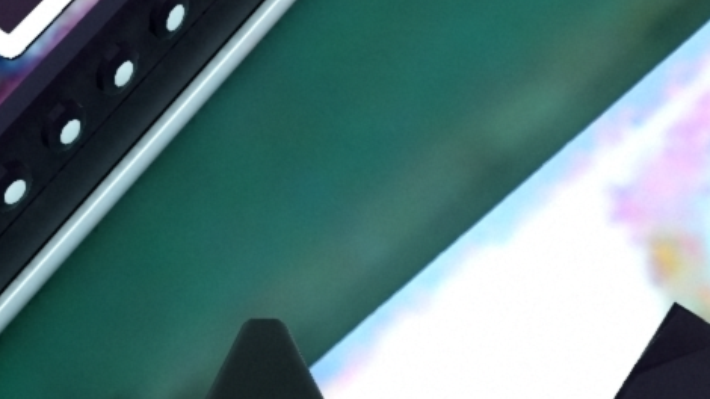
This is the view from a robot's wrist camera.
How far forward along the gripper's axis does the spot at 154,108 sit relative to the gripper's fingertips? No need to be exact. about 4 centimeters
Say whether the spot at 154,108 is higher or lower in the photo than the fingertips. higher
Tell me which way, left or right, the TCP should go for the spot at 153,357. left
